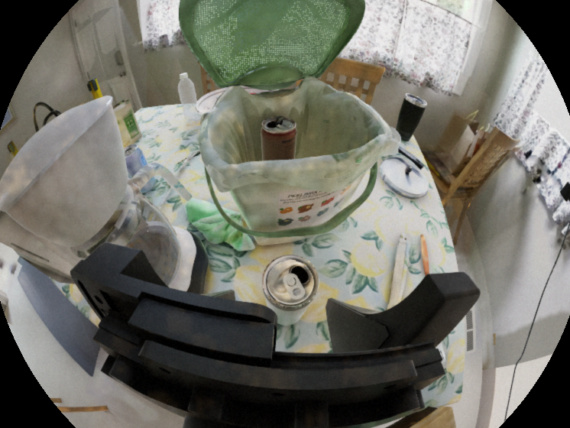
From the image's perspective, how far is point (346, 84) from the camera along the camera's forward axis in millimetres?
812

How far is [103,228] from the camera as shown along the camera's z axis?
0.17 metres

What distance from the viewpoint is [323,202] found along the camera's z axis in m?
0.30

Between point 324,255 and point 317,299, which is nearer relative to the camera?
point 317,299

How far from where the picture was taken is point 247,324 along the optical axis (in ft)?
0.11

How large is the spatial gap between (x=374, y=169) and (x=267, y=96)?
228 millimetres

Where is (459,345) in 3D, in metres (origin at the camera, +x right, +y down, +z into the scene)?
(0.351, 0.264, 0.248)

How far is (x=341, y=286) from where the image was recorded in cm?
34.1

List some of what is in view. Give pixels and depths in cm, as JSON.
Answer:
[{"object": "wooden slotted utensil", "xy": [399, 261], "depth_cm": 35.8}, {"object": "chair", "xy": [451, 188], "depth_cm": 97.2}, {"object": "pale green container", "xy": [223, 141], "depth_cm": 25.0}, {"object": "round silver pot lid", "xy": [395, 176], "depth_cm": 48.7}, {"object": "white coffee maker", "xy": [86, 193], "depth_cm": 11.3}, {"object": "silver can", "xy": [283, 293], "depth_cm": 18.6}]

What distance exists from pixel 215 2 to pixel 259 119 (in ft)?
0.69

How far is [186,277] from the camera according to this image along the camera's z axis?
289 millimetres

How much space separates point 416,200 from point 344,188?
0.31 m

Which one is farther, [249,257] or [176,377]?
[249,257]

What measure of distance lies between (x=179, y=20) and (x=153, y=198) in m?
0.41

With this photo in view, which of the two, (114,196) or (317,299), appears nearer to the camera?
(114,196)

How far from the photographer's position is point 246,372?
2.4cm

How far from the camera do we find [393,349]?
0.03 metres

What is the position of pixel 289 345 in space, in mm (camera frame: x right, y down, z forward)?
(7, 207, 279)
